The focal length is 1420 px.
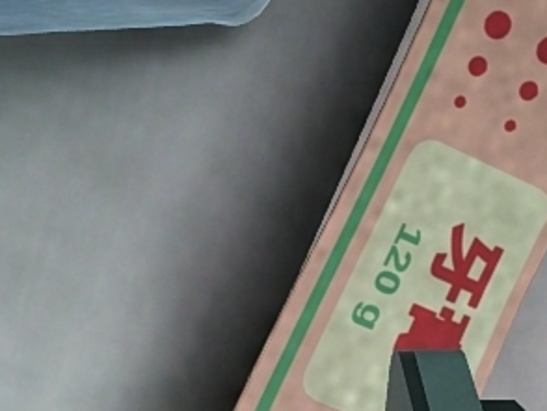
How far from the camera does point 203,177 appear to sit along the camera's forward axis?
29.6cm

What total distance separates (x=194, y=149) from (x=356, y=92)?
1.39 inches

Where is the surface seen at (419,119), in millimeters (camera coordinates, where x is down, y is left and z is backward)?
(-15, -26, -262)

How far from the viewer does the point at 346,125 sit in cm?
29.7

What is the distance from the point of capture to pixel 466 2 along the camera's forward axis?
0.261m

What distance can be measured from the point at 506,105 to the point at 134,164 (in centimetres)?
7.8

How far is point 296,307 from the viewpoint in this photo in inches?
10.31

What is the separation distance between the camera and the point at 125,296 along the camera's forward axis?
297 millimetres

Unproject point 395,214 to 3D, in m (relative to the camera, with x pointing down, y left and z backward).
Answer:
(0.002, -0.022, -0.263)

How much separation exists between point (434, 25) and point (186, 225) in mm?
69

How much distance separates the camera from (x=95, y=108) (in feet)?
0.965

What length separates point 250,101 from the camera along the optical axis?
29.6cm

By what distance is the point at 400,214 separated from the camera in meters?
0.263

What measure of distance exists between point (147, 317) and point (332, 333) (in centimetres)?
5.0

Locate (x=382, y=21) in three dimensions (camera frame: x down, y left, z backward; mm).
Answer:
(-37, -22, -296)

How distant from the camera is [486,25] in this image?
262mm

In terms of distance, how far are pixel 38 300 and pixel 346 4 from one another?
88 millimetres
